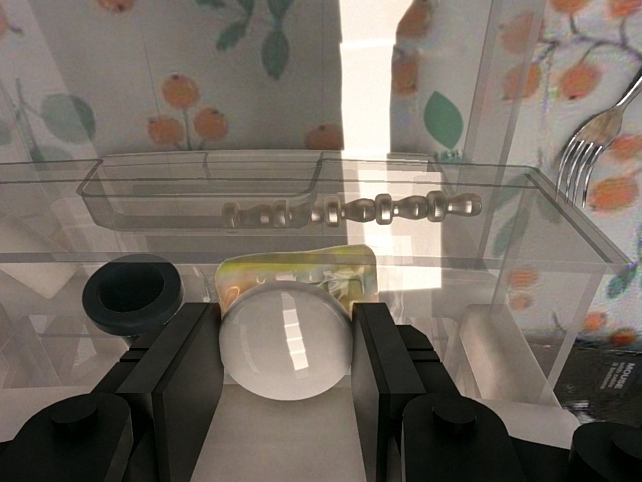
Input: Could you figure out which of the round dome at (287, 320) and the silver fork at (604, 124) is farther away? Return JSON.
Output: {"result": "silver fork"}
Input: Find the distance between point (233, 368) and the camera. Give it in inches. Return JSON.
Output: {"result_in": 3.8}
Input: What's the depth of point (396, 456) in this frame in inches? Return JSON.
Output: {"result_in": 2.2}
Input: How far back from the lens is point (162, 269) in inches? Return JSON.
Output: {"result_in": 5.8}
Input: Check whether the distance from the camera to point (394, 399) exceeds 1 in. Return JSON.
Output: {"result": true}
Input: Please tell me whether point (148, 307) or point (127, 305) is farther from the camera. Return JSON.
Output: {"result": "point (127, 305)"}
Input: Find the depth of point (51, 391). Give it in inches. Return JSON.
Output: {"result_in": 4.7}
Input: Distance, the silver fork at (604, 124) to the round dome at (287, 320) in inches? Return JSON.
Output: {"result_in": 10.2}
